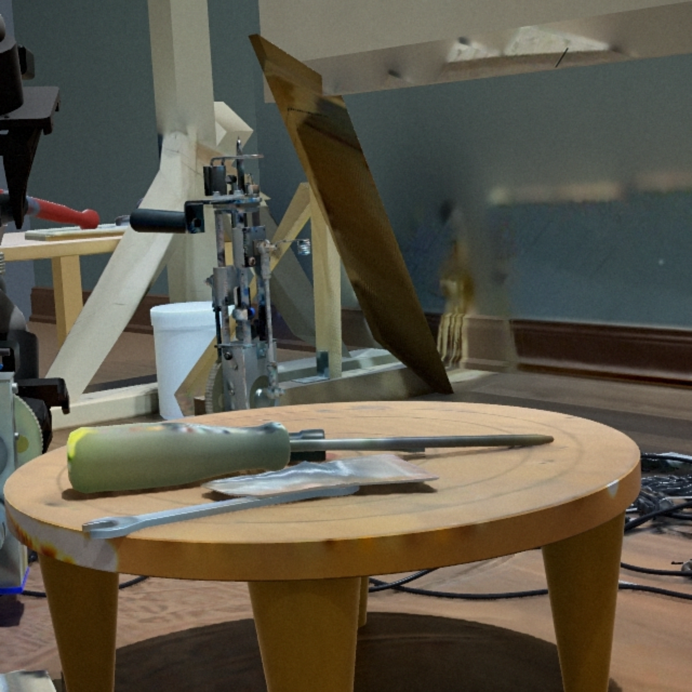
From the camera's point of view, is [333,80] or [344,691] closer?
[344,691]

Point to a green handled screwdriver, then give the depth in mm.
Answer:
[114,470], 672 mm

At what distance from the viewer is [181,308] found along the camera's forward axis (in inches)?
67.42

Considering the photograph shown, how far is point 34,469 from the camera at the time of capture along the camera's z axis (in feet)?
2.455

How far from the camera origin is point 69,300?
7.566 feet

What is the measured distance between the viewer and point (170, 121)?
1.795 metres

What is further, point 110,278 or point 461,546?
point 110,278

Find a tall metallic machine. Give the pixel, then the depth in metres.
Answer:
(247,369), 1.210 metres

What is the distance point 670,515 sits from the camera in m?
1.107

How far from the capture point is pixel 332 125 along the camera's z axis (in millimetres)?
1643

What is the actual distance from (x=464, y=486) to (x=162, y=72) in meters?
1.256

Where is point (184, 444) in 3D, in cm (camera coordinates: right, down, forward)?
(-8.2, 5.0, 68.1)

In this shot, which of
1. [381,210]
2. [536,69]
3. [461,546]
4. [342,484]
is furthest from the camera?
[381,210]

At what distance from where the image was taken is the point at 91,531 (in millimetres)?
594

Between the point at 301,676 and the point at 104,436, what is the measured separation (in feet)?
0.543

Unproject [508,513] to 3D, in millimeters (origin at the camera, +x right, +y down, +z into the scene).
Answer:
(73, 75, 601)

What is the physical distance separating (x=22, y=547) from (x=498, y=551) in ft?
1.531

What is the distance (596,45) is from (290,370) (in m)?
0.743

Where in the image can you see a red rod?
[66,217]

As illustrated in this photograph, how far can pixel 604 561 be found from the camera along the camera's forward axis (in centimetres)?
72.5

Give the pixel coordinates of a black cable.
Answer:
[474,596]

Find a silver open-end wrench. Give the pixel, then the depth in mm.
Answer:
(92, 527), 607 mm
